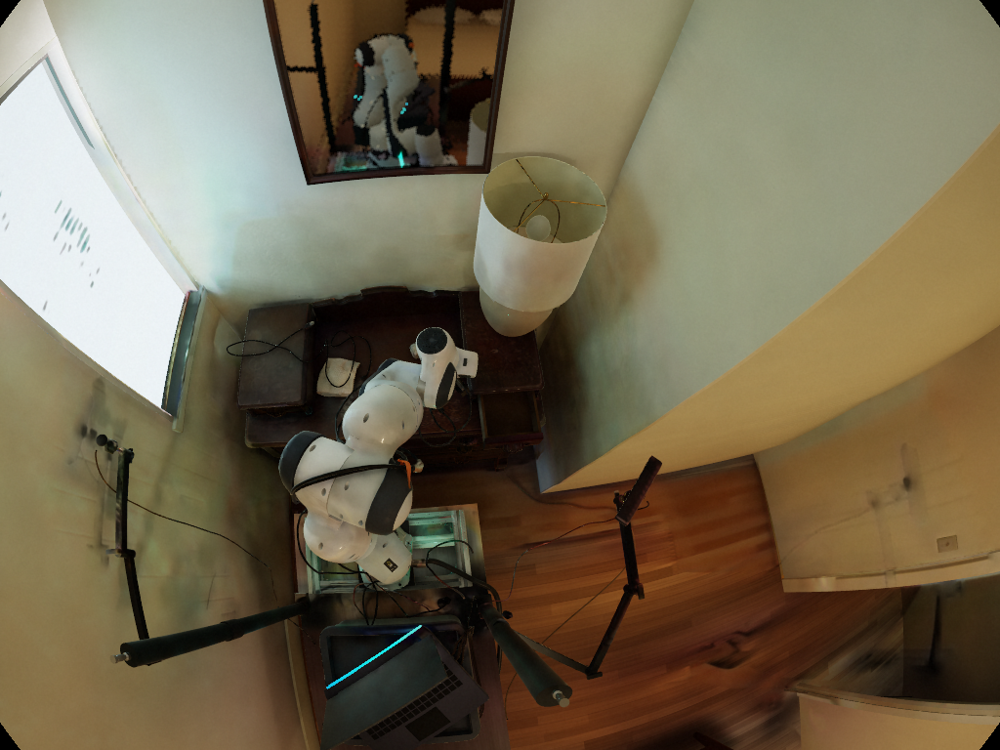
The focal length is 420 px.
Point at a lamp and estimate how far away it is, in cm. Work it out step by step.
Location: (506, 262)
Edges: (476, 240), (590, 254)
Span in the image = √((590 − 476)² + (254 − 240)²) = 115 px
Actual span ≈ 26.7 cm
Distance from the camera = focal length × actual span / span in the image = 420 × 26.7 / 115 = 97.5 cm
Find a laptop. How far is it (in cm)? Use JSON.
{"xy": [374, 703], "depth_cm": 68.8}
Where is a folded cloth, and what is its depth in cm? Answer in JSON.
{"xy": [342, 365], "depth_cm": 137.6}
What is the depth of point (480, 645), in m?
1.103
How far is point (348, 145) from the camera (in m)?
0.832
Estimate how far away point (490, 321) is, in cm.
126.3
